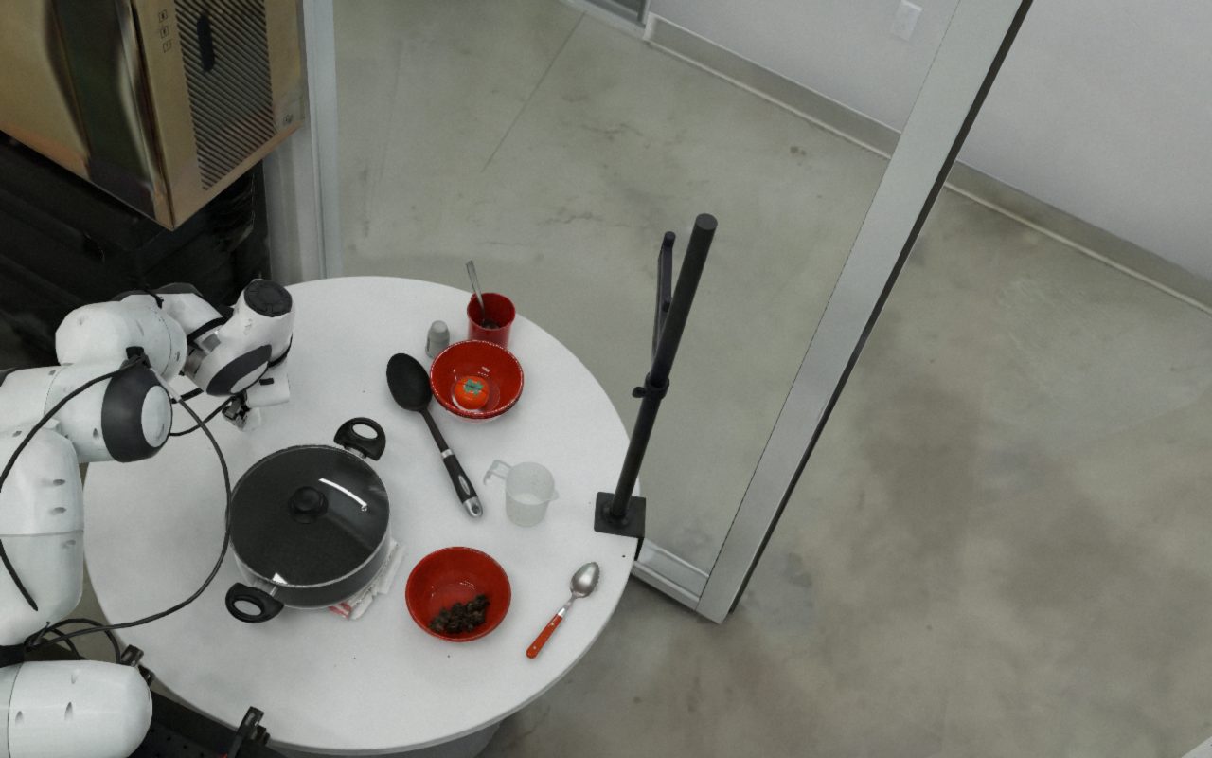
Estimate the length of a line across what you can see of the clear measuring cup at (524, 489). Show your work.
Real span: about 12.0 cm
Edges: (494, 459), (546, 511)
Span in pixels = sqrt((546 - 494)^2 + (511 - 459)^2) = 74 px
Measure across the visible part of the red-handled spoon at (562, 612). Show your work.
Real span: about 18.9 cm
Edges: (533, 658), (596, 563)
Span in pixels = sqrt((596 - 533)^2 + (658 - 563)^2) = 114 px
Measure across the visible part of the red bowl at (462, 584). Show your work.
Real span: about 16.2 cm
Edges: (405, 594), (511, 594)
Span in pixels = 511 - 405 = 106 px
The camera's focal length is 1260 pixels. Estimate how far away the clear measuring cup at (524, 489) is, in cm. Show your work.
Depth = focal length * real span / span in pixels = 1260 * 12.0 / 74 = 204.3 cm
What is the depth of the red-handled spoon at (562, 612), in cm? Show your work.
Depth = focal length * real span / span in pixels = 1260 * 18.9 / 114 = 208.9 cm
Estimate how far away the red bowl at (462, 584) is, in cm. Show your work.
Depth = focal length * real span / span in pixels = 1260 * 16.2 / 106 = 192.6 cm
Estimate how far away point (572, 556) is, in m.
2.078
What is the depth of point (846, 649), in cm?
286.2
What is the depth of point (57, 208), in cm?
220.4
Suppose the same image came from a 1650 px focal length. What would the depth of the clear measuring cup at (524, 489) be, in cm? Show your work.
Depth = focal length * real span / span in pixels = 1650 * 12.0 / 74 = 267.6 cm
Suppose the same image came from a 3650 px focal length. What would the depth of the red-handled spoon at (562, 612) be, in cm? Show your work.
Depth = focal length * real span / span in pixels = 3650 * 18.9 / 114 = 605.1 cm
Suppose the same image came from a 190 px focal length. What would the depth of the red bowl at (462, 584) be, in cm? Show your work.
Depth = focal length * real span / span in pixels = 190 * 16.2 / 106 = 29.0 cm
